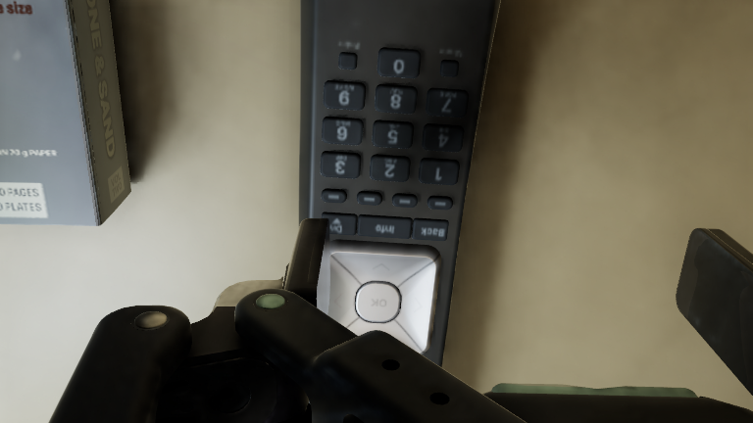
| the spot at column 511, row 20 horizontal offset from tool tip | 7 mm to the right |
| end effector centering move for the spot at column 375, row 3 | 32 mm to the left, then 56 mm up |
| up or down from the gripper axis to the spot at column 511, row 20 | up |
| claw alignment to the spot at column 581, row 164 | 33 mm to the right, then 7 mm up |
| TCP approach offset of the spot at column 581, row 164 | 38 mm |
